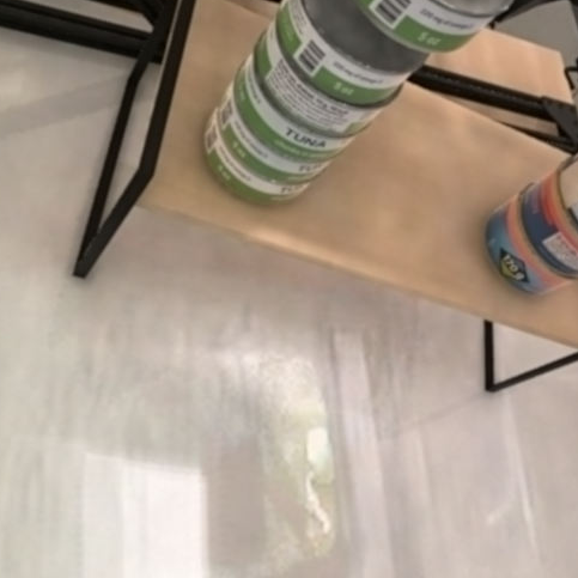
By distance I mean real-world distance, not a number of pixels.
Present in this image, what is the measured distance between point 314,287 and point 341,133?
0.263m

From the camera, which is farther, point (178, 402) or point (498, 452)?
point (498, 452)

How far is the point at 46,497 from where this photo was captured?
20.66 inches

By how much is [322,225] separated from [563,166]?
185mm

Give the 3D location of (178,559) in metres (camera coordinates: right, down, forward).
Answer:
(-0.080, 0.196, 0.548)

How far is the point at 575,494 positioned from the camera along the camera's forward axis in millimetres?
730

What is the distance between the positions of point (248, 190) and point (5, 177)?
220mm

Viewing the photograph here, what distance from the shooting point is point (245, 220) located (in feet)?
1.653

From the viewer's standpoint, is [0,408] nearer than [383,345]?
Yes

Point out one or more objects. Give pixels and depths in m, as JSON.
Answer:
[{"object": "wooden shelf", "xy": [415, 147], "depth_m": 0.601}]

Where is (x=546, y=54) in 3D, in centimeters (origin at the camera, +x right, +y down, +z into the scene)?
(35.2, -32.1, 98.0)

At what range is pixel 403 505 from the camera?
2.111 feet

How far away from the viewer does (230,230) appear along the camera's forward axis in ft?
1.636

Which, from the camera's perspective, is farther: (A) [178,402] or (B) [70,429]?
(A) [178,402]

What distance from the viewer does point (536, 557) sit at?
2.246 ft

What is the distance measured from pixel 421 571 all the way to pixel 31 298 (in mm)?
389

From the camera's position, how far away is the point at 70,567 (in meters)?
0.516

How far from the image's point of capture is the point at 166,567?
543 millimetres
